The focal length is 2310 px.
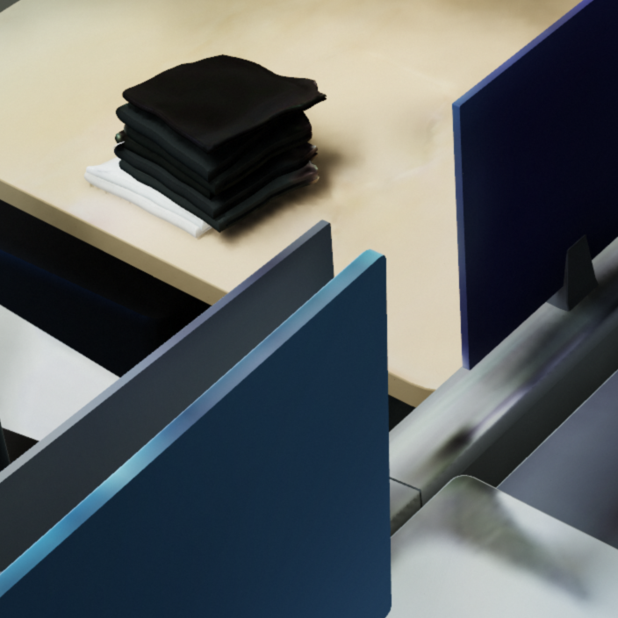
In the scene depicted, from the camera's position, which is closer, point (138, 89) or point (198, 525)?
point (198, 525)

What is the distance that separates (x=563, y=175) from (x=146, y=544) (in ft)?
3.154

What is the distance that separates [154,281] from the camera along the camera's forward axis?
324.9 centimetres

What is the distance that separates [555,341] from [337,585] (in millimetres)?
713

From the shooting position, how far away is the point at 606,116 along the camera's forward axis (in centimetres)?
225.1

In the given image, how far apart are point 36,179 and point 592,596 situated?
92.8 cm

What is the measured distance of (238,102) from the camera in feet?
8.393

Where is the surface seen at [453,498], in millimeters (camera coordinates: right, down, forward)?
(132, 173, 2119)

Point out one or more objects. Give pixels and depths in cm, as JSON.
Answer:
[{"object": "folded black towel", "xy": [200, 95], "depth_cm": 257.4}, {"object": "cloth", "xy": [162, 207], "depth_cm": 256.9}]

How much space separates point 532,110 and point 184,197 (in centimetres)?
53.6

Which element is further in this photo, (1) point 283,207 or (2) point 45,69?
(2) point 45,69

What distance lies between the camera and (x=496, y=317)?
2.220 meters

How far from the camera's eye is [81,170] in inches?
104.39

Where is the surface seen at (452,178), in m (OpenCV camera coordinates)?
(0.162, -0.147, 2.607)

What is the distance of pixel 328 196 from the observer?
2592 millimetres

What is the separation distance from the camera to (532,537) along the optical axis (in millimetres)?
2075

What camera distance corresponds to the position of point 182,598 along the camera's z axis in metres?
1.422

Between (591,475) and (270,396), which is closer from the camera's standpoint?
(270,396)
